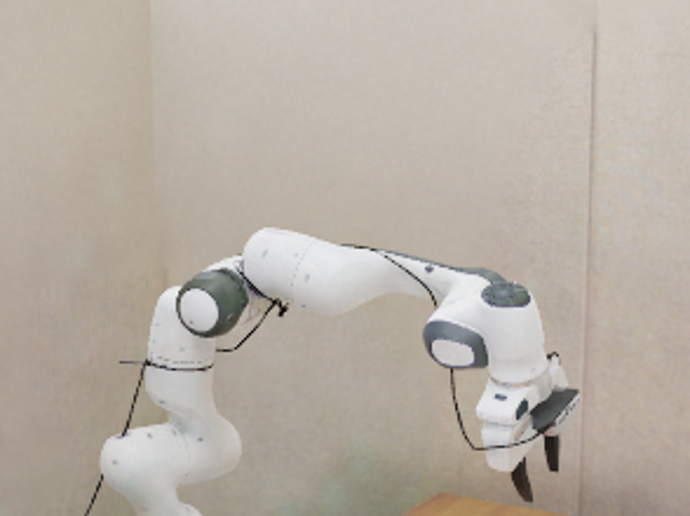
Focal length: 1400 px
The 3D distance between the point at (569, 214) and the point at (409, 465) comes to 2.0ft.
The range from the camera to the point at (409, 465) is 9.2ft.
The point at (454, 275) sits 7.1ft from the camera.
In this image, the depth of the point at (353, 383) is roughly 9.3ft.
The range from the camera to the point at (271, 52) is 9.3ft.
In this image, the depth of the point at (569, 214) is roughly 8.6ft.
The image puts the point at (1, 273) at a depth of 8.5ft.
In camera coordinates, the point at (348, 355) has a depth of 9.3ft.
